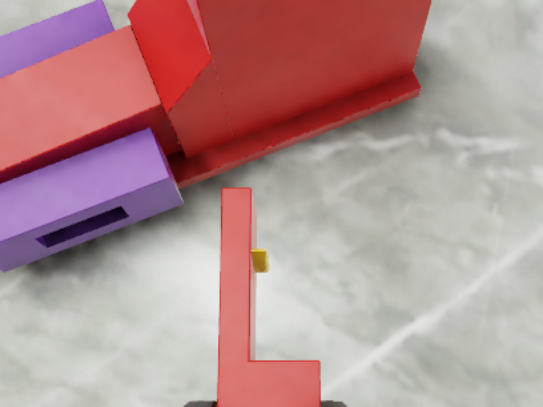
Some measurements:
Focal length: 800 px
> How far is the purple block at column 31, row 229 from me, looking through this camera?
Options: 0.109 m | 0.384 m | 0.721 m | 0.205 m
0.205 m
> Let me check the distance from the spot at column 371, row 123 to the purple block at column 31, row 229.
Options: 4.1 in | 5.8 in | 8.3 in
4.1 in
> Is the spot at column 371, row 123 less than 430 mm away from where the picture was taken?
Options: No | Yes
Yes
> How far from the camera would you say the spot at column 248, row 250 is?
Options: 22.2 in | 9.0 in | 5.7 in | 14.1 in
5.7 in
